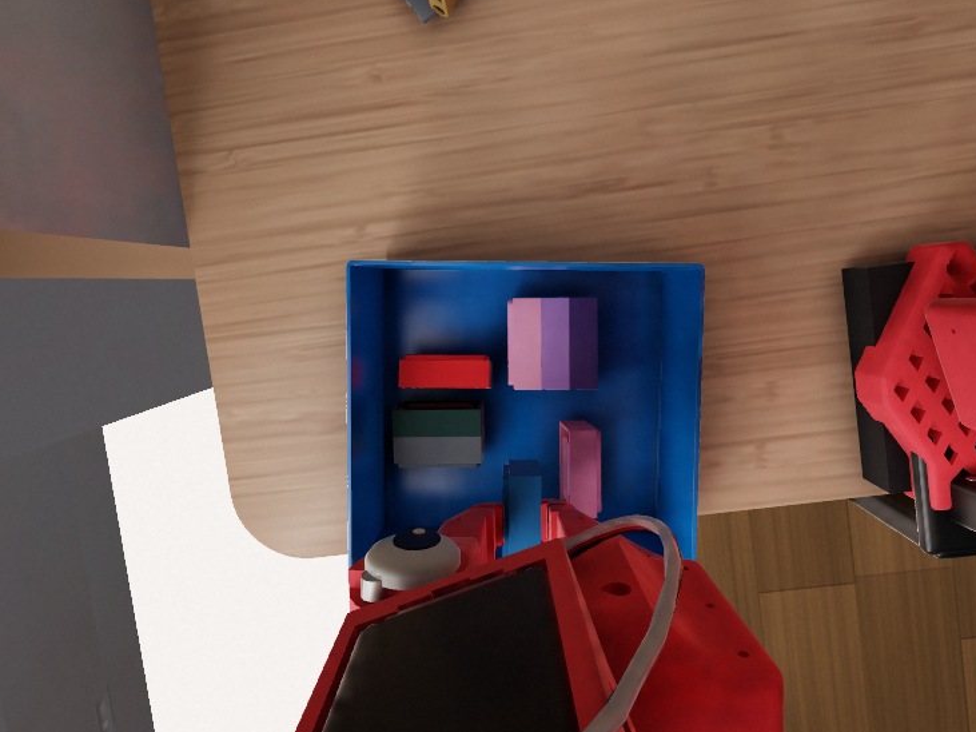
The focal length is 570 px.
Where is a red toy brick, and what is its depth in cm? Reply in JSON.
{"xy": [442, 365], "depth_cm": 19.9}
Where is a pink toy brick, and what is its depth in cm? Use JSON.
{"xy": [576, 461], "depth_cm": 19.8}
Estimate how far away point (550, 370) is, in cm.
19.7
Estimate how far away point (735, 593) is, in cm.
96.4
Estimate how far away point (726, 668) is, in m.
0.08
